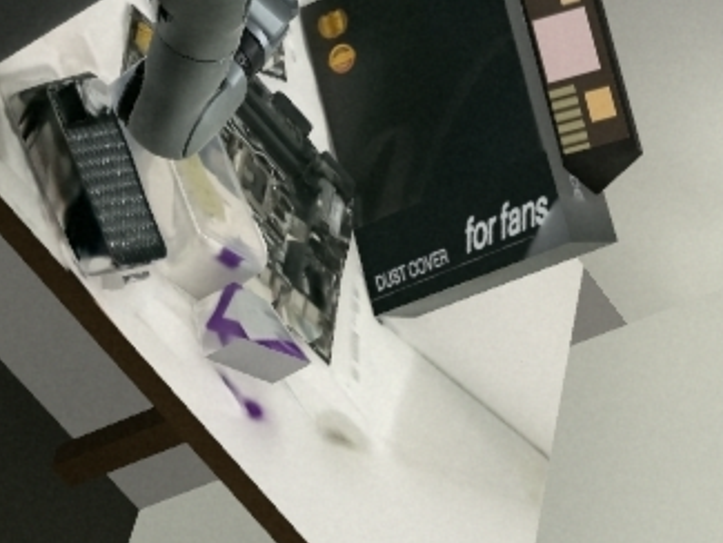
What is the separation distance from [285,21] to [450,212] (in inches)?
18.58

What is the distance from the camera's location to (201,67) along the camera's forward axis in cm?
215.7

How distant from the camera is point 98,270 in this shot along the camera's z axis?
2402mm

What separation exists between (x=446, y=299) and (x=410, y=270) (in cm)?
5.6

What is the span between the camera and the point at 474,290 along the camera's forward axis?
2809 millimetres

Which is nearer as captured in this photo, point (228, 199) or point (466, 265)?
point (228, 199)

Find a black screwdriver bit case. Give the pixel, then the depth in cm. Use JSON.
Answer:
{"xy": [121, 230], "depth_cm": 241.8}

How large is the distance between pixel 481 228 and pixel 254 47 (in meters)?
0.496

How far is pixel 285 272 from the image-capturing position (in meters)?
2.677

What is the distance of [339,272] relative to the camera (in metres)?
2.752

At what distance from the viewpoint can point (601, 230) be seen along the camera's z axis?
274.2cm

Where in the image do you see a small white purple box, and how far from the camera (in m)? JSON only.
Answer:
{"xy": [241, 337], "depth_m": 2.507}

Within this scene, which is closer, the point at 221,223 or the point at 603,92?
the point at 221,223

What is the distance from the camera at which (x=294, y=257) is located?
2696 mm

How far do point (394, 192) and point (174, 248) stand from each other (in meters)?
0.377

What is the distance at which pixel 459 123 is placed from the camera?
2771 millimetres

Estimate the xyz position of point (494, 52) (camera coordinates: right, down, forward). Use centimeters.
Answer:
(13.1, -21.5, 275.8)

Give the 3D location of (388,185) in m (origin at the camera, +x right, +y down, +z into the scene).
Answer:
(0.027, -0.085, 2.808)

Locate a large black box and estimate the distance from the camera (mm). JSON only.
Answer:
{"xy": [448, 36], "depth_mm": 2788}
